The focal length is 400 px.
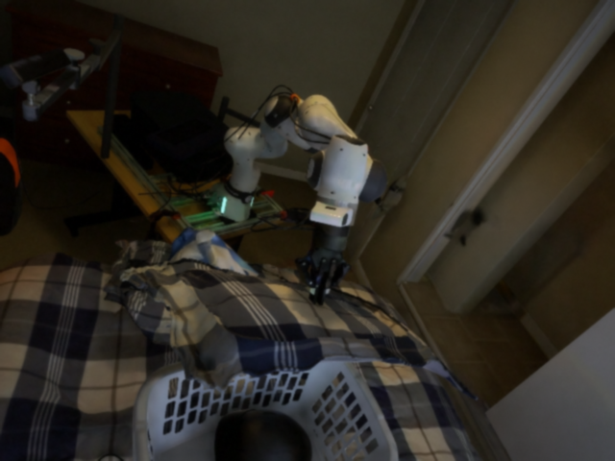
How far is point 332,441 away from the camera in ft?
3.998

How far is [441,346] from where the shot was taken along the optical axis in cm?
220.2

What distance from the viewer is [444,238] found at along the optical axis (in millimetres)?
2366

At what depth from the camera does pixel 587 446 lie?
1.511m

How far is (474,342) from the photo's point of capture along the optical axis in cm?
233.4

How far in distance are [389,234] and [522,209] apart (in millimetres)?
848

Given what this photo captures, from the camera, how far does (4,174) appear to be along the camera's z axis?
131.4cm

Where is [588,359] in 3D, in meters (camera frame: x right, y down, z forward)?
(1.077, 0.495, 1.550)

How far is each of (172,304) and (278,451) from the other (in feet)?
1.825

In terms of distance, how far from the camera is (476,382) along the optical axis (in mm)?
2083

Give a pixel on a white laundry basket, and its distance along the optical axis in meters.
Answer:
[191, 440], 1.104 meters

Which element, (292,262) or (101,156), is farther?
(292,262)

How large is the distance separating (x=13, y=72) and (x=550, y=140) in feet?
7.328

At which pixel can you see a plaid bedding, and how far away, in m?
(208,298), 0.747 m

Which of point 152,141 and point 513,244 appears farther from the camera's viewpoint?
point 513,244

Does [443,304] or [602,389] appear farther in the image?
[443,304]

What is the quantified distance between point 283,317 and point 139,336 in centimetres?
76.2

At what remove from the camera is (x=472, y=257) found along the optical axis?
2.420 meters

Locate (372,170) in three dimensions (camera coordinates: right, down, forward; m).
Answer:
(0.143, -0.133, 0.893)
